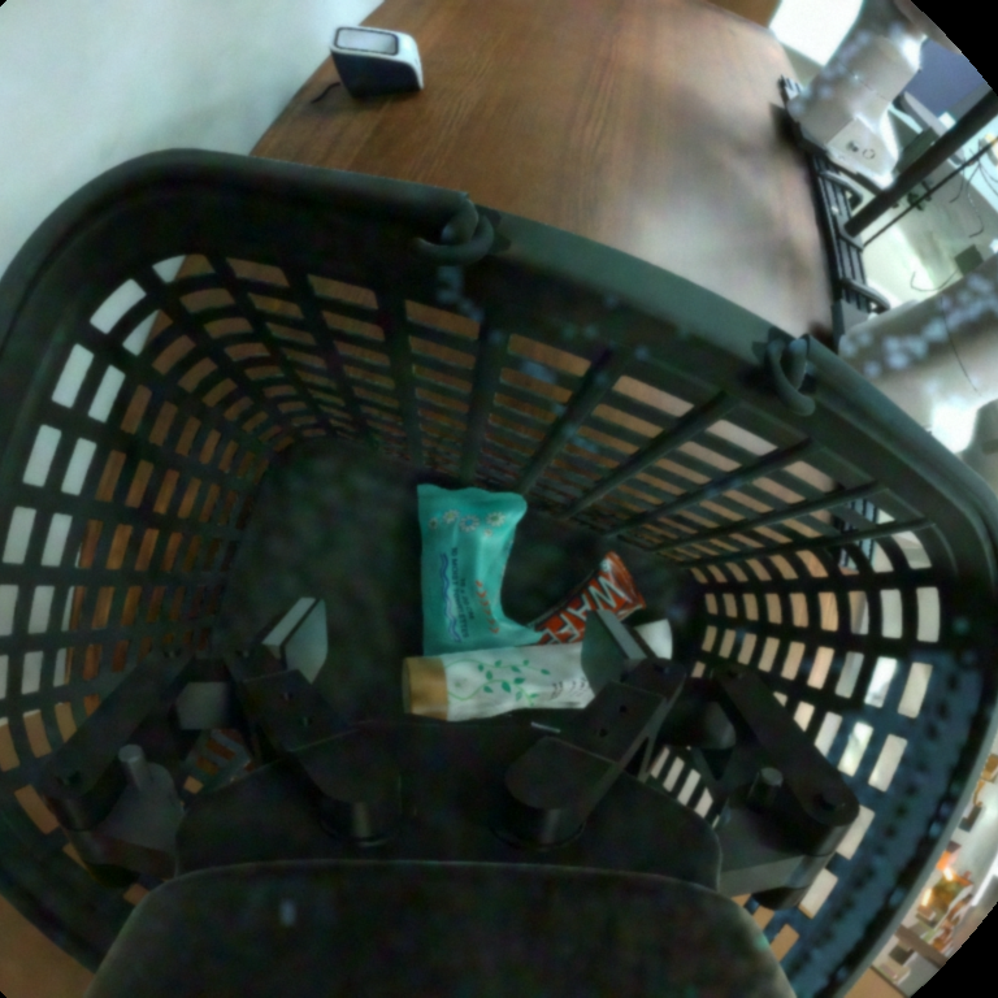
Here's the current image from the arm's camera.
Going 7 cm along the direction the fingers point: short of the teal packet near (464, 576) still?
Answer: yes
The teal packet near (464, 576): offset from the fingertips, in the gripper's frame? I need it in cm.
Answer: The gripper should go 0.4 cm to the right, 2.6 cm down and 13.1 cm forward.
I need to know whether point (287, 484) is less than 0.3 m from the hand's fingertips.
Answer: yes
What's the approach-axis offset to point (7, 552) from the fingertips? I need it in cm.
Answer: It's 10.7 cm.
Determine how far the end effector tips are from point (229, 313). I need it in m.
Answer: 0.162 m away.
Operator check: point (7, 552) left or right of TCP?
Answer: Looks like left.
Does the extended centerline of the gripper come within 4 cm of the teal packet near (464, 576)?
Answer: yes
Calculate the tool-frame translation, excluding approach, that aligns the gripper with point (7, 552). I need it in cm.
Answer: In the gripper's frame, pointing the fingers straight at point (7, 552) calls for a shift of 38.7 cm to the left and 2.1 cm down.
